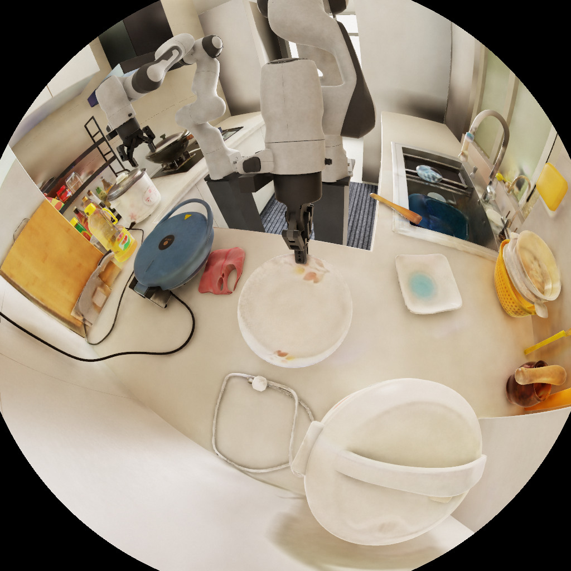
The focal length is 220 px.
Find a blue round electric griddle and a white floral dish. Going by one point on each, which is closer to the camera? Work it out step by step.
Blue round electric griddle: at (182, 243), depth ≈ 55.8 cm
White floral dish: at (319, 306), depth ≈ 40.1 cm
Compare the depths: 40.1 < 55.8
Closer: white floral dish
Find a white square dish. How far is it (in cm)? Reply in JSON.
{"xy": [434, 294], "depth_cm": 44.1}
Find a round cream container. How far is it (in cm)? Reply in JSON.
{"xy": [523, 254], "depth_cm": 32.4}
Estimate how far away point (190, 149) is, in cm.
130.8
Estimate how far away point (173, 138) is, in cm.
98.3
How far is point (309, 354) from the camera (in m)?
0.365
